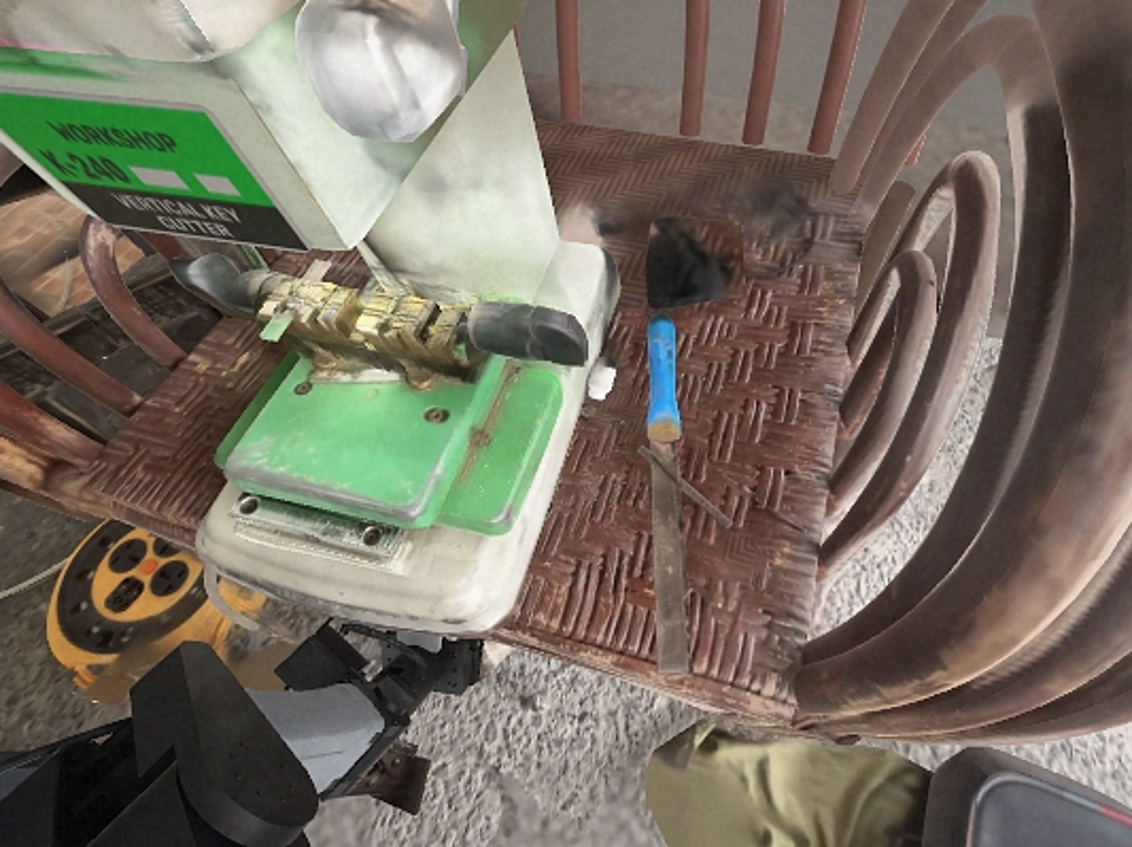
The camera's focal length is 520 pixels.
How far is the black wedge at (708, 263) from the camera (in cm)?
45.6
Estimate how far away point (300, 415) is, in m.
0.293
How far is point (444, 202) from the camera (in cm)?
30.1
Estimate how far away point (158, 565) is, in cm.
67.2
